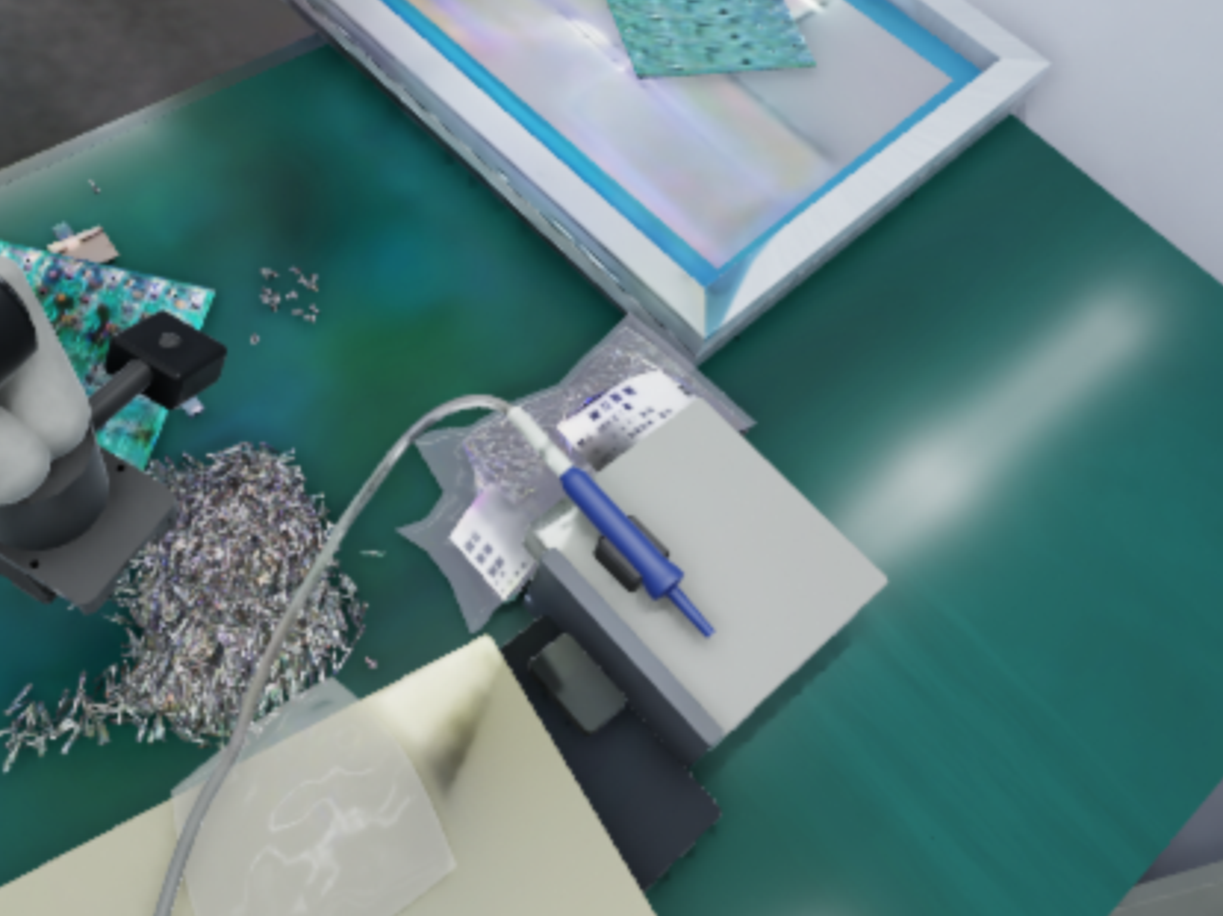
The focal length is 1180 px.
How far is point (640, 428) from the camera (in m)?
0.71
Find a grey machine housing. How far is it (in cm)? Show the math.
Location: (691, 637)
Endpoints: (518, 406), (789, 677)
Apparent size = √((789 - 518)² + (677 - 406)²) = 383 px
Real size ≈ 20.3 cm
Distance = focal length × real size / apparent size = 1180 × 20.3 / 383 = 62.5 cm
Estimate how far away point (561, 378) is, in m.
0.77
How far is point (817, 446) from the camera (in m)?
0.77
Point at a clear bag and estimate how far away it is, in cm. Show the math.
Location: (322, 829)
Endpoints: (188, 894), (414, 769)
Apparent size = √((414 - 188)² + (894 - 769)²) = 258 px
Real size ≈ 11.4 cm
Distance = focal length × real size / apparent size = 1180 × 11.4 / 258 = 52.1 cm
